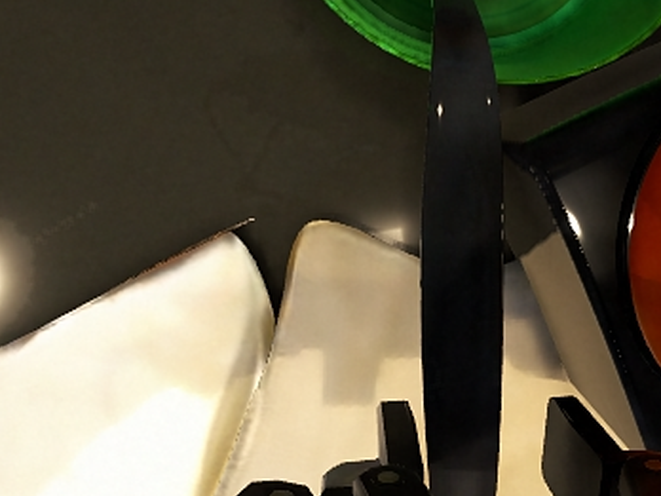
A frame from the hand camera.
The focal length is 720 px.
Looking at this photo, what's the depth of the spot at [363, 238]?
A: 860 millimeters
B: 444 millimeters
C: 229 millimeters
C: 229 millimeters
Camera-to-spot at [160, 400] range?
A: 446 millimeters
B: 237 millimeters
B: 237 millimeters
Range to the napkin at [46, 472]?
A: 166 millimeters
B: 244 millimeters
B: 244 millimeters
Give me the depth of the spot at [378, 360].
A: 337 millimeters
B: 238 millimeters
B: 238 millimeters
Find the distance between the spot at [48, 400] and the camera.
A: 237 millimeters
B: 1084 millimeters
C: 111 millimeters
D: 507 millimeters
A: 237 millimeters
